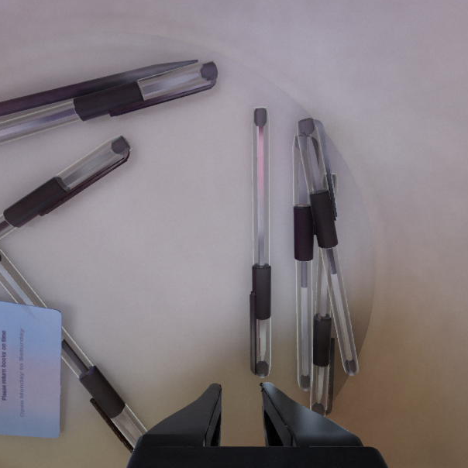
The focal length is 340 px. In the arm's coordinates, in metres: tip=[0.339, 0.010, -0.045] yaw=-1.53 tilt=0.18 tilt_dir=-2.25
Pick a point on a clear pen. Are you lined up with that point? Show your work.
Clear pen: at (263, 149)
Where the gripper would land: (231, 351)
Error right in the picture: about 0.015 m
Error up in the picture: about 0.118 m
Picture right, in the arm's axes = (cos(yaw), sin(yaw)) = (cos(-1.53), sin(-1.53)) = (0.041, -0.999)
Picture up, in the arm's axes = (-sin(yaw), cos(yaw)) = (0.999, 0.041)
Move = error right * picture right + error up * picture up = 0.015 * (0.041, -0.999) + 0.118 * (0.999, 0.041) = (0.118, -0.010) m
New position = tip + move = (0.339, 0.010) + (0.118, -0.010) = (0.457, 0.000) m
Length of the move = sqrt(0.118^2 + (-0.010)^2) = 0.118 m
Lined up (within 0.02 m)? 0.118 >= 0.02, so no
